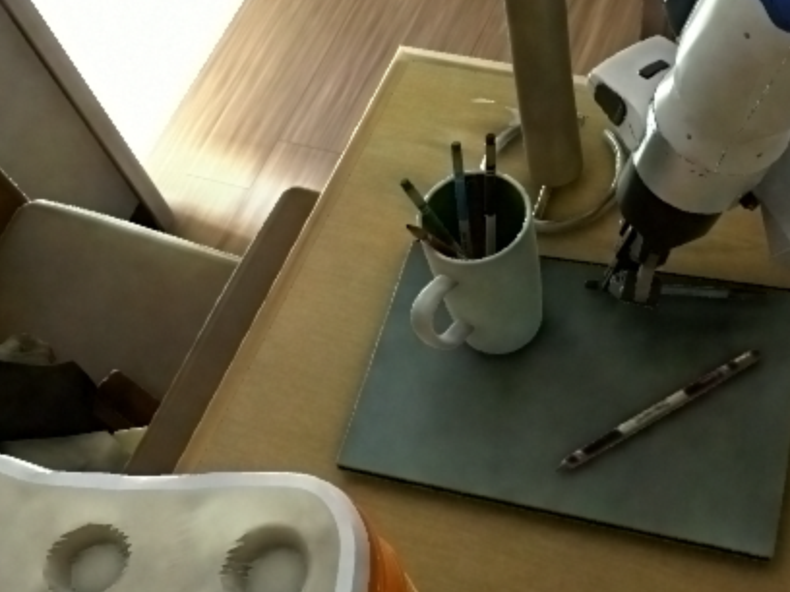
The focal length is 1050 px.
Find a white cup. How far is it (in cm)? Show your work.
Location: (498, 289)
Endpoints: (427, 263), (539, 263)
Size in the image = 539 - 427 = 112 px
Physical size: about 8.8 cm
Depth = focal length * physical size / size in the image = 1050 * 8.8 / 112 = 82.5 cm
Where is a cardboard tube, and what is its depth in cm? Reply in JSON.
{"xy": [541, 20], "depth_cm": 78.7}
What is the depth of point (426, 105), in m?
1.058
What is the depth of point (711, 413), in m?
0.817
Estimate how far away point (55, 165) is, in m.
1.753
